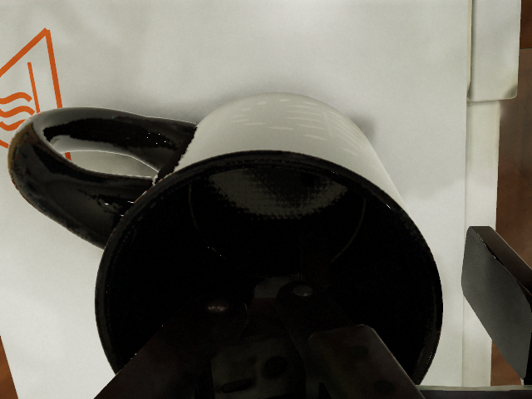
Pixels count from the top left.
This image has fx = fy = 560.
- I'm trying to aim at the spot at (x=465, y=91) — tell me the sideways and up/down shift.
- 34 mm right and 40 mm up to line up with the spot at (x=465, y=91).
- how much to move the arm left or right and up or down so it lines up with the spot at (x=202, y=12)
- 63 mm left and 68 mm up in the tool frame.
- What is the separation between the fingertips and the spot at (x=24, y=238)?
- 154 mm in a straight line.
- how far forward along the gripper's axis is the spot at (x=202, y=12) relative to the finger tips
- Something like 58 mm.
- Checking: how far is the spot at (x=465, y=91) from my camera right now?
- Approximately 208 mm.
